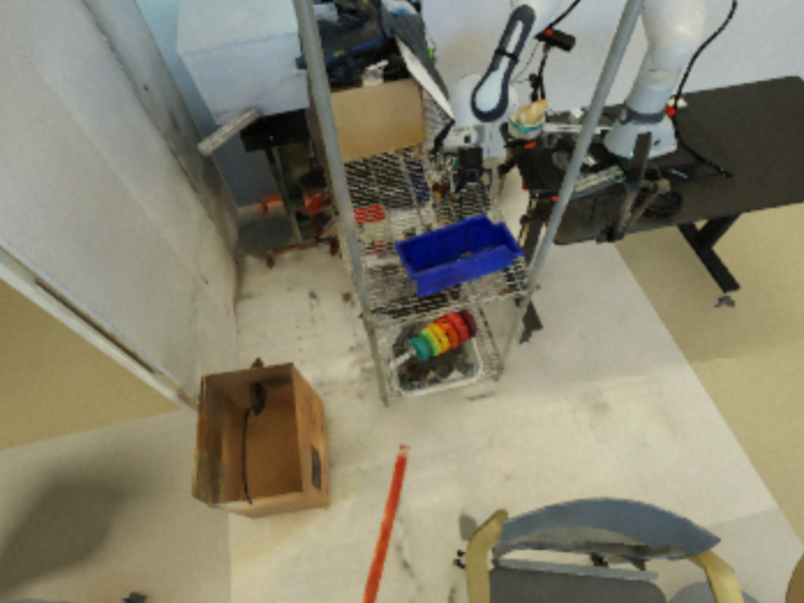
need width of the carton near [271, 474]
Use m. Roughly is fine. 0.5 m
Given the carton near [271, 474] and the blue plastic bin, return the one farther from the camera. the carton
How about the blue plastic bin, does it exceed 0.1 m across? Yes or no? yes
